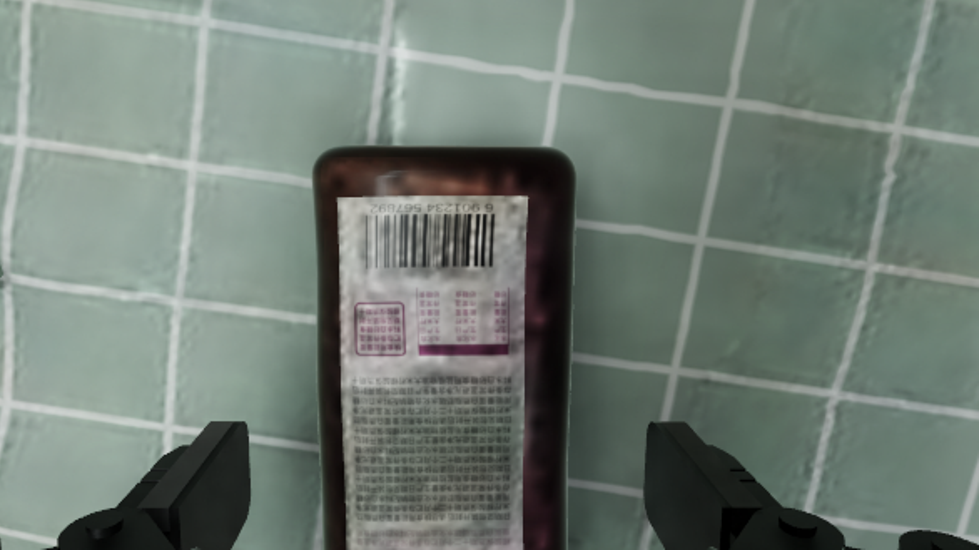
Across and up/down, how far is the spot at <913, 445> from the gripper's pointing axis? right by 13.8 cm, down by 1.9 cm
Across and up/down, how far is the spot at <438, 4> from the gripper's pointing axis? left by 0.2 cm, up by 10.6 cm
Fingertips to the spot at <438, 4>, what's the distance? 11.5 cm
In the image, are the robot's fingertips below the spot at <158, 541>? no
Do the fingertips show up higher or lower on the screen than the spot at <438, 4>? lower
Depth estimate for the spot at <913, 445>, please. 19.3 cm
